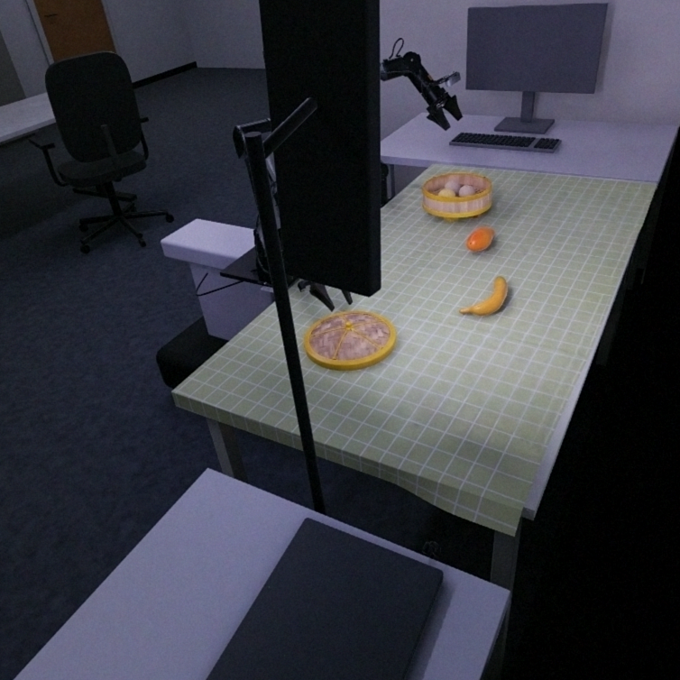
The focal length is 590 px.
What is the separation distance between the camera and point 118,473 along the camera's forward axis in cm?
216.4

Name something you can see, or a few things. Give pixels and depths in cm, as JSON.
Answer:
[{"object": "yellow rimmed steamer basket", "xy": [484, 200], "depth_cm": 183.6}, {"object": "keyboard", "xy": [494, 141], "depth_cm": 241.6}, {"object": "screen", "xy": [541, 64], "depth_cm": 240.6}, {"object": "yellow banana", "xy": [501, 289], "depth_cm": 146.2}, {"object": "yellow rimmed steamer lid", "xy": [330, 335], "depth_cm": 138.6}, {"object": "orange mango", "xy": [476, 243], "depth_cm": 166.9}]

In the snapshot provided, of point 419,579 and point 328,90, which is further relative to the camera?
point 419,579

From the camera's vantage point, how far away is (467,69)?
8.411ft

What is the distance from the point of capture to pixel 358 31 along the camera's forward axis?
0.751 m

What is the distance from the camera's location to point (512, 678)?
1392 mm

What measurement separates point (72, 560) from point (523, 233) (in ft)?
5.714

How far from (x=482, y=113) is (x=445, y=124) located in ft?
3.573

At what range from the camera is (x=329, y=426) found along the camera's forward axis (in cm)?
118.3

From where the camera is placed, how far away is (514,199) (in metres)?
1.980

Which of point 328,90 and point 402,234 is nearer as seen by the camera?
point 328,90

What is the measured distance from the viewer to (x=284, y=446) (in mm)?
2191

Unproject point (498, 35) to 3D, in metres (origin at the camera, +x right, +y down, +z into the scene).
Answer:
(0.653, -1.255, 2.428)

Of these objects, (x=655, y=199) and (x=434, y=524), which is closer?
(x=434, y=524)

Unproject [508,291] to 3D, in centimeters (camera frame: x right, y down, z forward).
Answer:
(43.5, -12.5, 152.2)

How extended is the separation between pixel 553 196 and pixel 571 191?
0.071 meters

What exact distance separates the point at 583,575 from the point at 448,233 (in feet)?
3.515

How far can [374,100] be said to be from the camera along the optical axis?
80.4 centimetres
